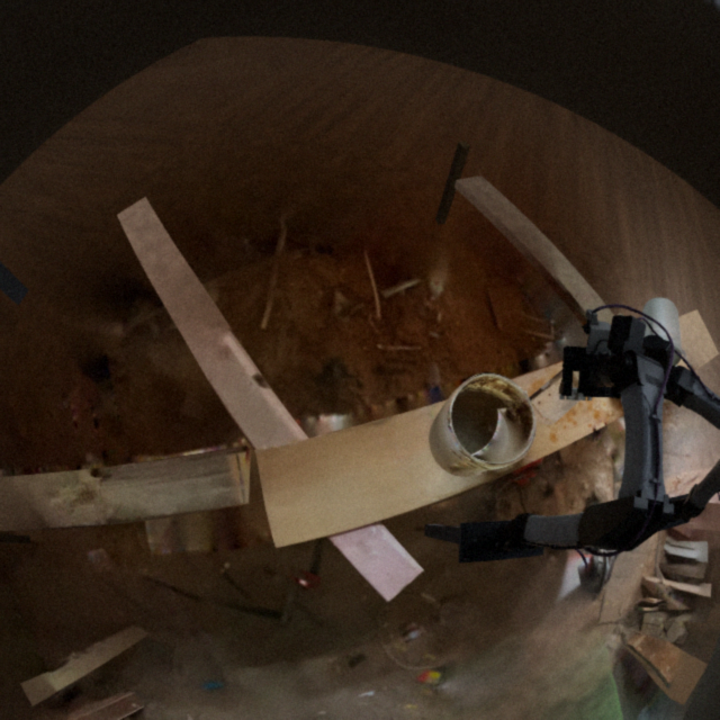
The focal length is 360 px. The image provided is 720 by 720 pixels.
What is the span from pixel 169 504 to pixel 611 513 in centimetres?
91.3

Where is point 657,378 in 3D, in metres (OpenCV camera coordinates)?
(0.465, 0.029, 0.433)

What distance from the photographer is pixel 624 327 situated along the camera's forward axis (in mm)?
517

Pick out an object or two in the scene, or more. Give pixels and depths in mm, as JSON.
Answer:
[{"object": "pink wooden beam", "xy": [223, 352], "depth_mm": 919}]

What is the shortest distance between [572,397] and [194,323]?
99.1cm

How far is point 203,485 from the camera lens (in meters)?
0.793

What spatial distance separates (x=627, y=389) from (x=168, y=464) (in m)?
0.992

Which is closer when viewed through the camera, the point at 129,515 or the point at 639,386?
the point at 639,386

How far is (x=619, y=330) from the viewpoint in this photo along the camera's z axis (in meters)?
0.526

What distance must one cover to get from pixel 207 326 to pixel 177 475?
410 mm

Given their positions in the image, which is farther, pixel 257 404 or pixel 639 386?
pixel 257 404

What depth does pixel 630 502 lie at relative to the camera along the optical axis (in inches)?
13.78

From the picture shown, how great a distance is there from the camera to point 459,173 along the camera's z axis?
156.3 centimetres

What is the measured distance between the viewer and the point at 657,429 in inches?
15.22

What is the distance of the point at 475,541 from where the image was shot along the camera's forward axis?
2.385 ft

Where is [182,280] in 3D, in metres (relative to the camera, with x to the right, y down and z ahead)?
(-0.545, -0.244, 1.007)

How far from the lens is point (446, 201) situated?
1733mm
